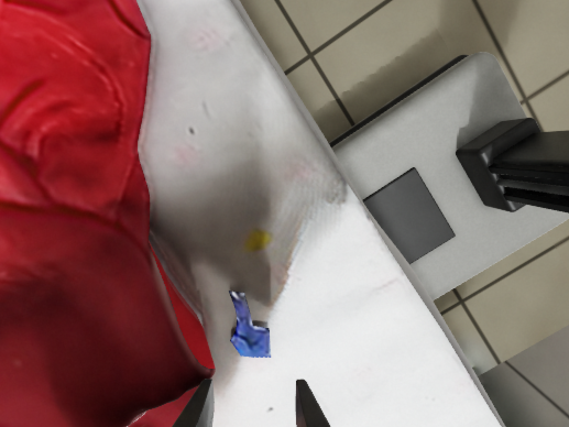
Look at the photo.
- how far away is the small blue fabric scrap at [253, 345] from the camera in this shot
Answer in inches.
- Roughly 5.4 in
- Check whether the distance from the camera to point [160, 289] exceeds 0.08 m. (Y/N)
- Y
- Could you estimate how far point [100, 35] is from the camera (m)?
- Roughly 0.094 m
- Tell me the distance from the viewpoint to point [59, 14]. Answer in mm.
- Roughly 91 mm
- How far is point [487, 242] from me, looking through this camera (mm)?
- Roughly 772 mm
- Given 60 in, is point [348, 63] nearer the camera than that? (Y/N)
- Y
